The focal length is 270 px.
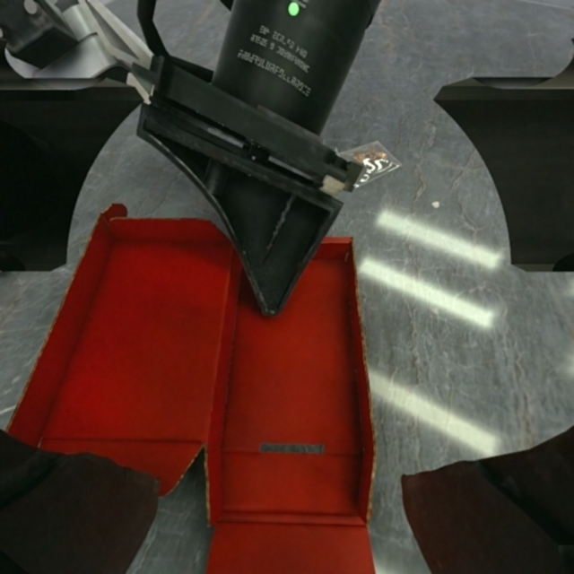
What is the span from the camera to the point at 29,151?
0.042 ft

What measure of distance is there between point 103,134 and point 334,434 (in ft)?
0.542

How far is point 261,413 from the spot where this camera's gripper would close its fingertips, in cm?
5.8

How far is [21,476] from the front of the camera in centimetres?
4.8

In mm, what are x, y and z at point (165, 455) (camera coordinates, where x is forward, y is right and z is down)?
(123, -55, 76)

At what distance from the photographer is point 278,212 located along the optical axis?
0.486ft

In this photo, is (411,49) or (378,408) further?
(411,49)

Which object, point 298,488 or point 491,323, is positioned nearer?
point 298,488

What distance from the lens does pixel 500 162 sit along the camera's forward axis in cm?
1.4

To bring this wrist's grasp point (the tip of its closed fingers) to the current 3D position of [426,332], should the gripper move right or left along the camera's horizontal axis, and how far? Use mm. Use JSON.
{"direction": "right", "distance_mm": 92}

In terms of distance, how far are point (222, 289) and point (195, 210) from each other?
9.7 centimetres

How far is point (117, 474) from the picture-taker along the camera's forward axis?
0.234ft

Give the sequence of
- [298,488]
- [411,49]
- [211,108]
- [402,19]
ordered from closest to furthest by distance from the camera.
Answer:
[211,108], [298,488], [411,49], [402,19]

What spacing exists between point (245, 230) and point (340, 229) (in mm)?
92

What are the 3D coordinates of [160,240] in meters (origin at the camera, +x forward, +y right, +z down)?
(0.176, -0.082, -0.030)

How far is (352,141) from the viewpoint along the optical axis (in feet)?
0.865

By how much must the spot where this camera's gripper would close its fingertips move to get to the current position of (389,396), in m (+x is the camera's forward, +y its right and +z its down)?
(0.061, 0.061, -0.001)

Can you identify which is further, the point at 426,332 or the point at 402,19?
the point at 402,19

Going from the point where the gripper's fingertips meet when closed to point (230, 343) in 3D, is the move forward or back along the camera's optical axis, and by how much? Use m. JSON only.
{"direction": "forward", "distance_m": 0.069}

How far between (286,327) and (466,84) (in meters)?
0.168

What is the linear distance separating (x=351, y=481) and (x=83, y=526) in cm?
11.9

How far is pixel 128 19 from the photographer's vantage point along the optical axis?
39.0 centimetres

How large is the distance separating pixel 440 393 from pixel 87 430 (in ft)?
0.618

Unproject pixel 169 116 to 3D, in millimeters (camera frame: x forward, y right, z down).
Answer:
(115, -50, -72)

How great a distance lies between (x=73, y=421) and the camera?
13.2 centimetres

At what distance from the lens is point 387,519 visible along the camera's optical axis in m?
0.134

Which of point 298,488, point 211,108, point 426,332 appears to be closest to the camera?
point 211,108
